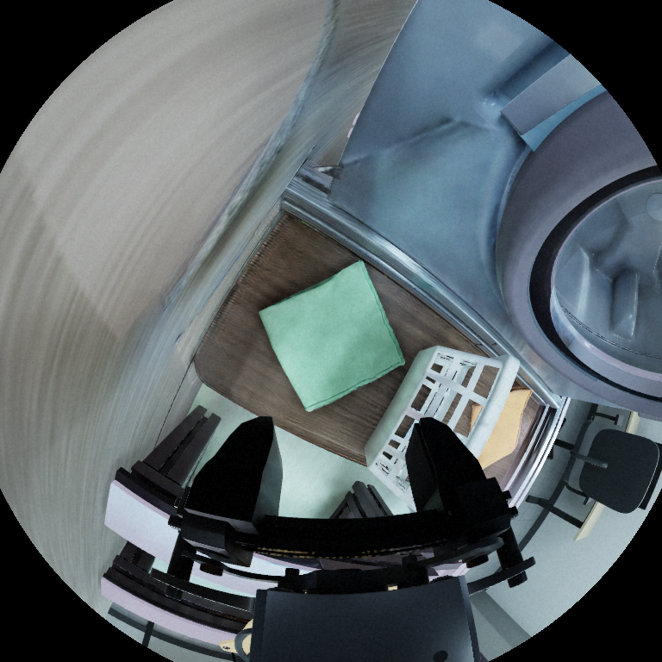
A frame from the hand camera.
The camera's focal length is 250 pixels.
In the gripper frame, how far must I translate up or down so I'm aligned with point (479, 240)?
Offset is 2.5 inches up.
In the gripper frame, how far must I translate up or down so I'm aligned with point (465, 294)?
Offset is 0.5 inches up.
In the gripper frame, how far must I translate up or down so I'm aligned with point (521, 427)?
Offset is 7.1 inches down.
Would a 1.9 inches advance of the TCP along its approach vector fall short of the green cloth @ (313, 350)? (yes/no)
yes
How far must the fingertips go to be at the white plastic basket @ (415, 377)?
I'd put it at 4.7 inches.
